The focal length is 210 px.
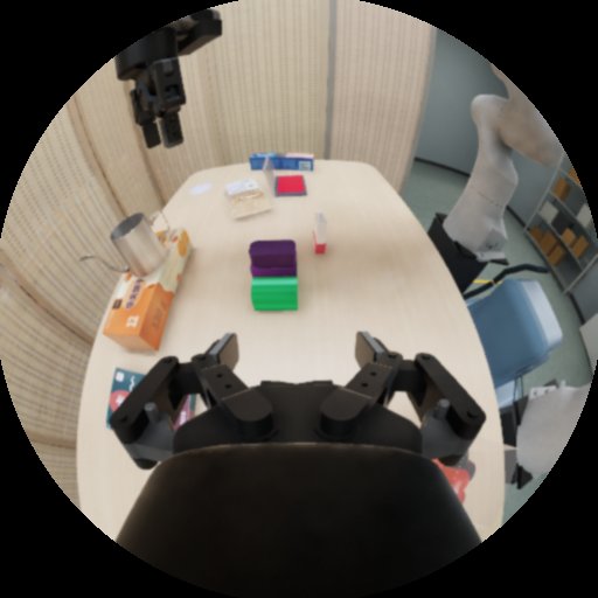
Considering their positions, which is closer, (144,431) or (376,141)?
(144,431)

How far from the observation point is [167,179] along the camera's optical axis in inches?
37.18

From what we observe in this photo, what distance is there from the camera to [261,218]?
0.429m

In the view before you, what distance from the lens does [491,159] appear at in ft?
0.744

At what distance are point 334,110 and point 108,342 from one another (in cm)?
119.1

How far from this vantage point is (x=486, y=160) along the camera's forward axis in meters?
0.238

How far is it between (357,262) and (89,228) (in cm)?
90.8

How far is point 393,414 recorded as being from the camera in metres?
0.060

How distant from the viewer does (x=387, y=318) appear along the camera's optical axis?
0.952ft

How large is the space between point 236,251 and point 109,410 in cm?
34.8

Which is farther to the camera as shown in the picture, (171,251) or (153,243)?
(171,251)

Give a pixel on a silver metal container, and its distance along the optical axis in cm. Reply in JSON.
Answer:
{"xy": [146, 250], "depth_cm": 24.9}

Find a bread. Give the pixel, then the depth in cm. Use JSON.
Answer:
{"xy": [249, 190], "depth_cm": 41.7}

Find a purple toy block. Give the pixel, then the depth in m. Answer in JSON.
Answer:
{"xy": [270, 251], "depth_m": 0.255}

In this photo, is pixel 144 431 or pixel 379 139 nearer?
pixel 144 431

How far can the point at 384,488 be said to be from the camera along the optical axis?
17mm

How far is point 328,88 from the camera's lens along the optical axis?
604mm

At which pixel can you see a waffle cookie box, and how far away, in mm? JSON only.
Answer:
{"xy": [130, 318], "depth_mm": 228}

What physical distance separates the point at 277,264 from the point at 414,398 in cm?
22.0

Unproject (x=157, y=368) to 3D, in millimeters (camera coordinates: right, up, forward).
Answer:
(-71, -35, 84)

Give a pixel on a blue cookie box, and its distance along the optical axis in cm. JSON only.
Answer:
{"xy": [291, 164], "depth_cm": 57.6}

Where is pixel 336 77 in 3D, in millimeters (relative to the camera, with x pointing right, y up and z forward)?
(172, 1002, 558)
